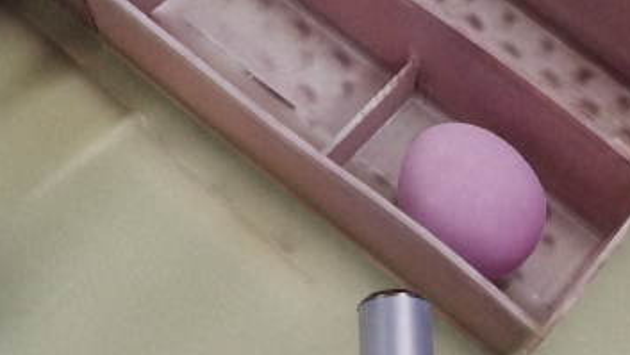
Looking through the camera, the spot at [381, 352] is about 148 millimetres away.
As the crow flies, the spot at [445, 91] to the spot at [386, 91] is 20 millimetres.
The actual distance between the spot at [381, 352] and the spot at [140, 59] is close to 153 millimetres.
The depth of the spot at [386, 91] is 258 millimetres.
